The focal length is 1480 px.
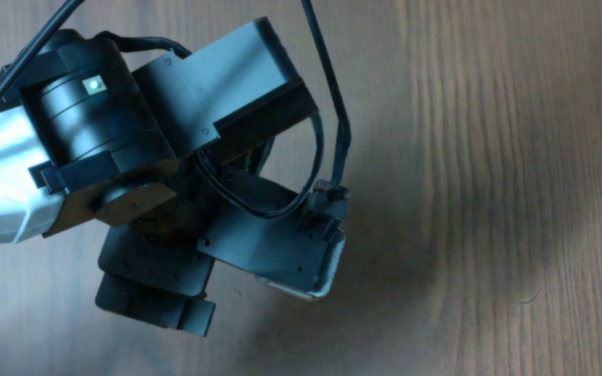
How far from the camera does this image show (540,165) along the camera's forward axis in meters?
1.102

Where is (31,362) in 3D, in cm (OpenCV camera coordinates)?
(-18.9, 12.2, 104.1)

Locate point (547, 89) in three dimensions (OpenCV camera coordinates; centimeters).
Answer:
(18.6, -7.5, 111.8)

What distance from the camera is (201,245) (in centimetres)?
83.0

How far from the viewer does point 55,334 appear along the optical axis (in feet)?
3.436

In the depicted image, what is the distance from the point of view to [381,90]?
43.68 inches

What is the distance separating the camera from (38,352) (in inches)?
41.08

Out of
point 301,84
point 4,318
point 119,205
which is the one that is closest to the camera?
point 119,205

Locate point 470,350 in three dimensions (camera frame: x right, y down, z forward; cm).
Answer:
(12.2, 11.7, 106.3)

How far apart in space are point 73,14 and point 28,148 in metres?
0.471

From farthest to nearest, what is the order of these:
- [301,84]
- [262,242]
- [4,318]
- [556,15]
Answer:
[556,15] > [4,318] > [262,242] > [301,84]

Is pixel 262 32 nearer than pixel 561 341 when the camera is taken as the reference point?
Yes

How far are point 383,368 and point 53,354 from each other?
0.233 m

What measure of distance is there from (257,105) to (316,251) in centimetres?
12.3

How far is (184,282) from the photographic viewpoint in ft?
2.736

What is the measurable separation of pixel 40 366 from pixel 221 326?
12.9 centimetres

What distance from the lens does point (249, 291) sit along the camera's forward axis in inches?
41.89

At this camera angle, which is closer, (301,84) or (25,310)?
(301,84)

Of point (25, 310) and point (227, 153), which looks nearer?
point (227, 153)

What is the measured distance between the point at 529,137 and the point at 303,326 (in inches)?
8.79

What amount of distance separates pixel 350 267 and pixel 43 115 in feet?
1.424

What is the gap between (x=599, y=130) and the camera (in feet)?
3.649

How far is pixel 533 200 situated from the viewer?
1.095 meters
